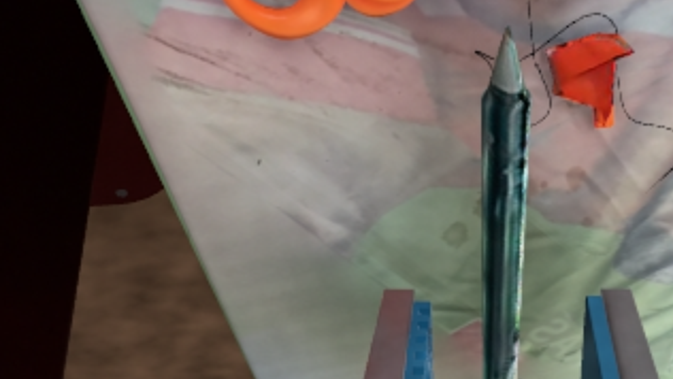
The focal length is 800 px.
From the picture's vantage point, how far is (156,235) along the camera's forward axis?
5.025 feet

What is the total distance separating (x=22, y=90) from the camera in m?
0.639

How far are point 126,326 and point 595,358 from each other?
1.659 m

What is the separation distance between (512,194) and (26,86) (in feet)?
1.851

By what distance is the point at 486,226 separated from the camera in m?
0.158

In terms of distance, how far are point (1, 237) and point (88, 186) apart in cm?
9.4

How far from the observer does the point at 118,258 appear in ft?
5.140

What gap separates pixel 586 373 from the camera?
0.490ft

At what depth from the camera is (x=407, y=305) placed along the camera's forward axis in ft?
0.498

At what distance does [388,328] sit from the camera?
147 millimetres

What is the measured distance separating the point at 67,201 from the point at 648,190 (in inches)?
16.73

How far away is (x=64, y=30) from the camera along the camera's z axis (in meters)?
0.715

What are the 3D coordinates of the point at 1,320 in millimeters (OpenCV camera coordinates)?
(-189, 74, 521)

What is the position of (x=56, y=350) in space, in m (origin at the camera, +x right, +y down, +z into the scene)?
(-0.163, 0.096, 0.538)

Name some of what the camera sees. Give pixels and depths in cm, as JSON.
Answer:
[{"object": "small orange fabric scrap", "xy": [576, 64], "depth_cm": 26.7}, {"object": "dark green pen", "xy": [499, 186], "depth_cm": 14.7}]
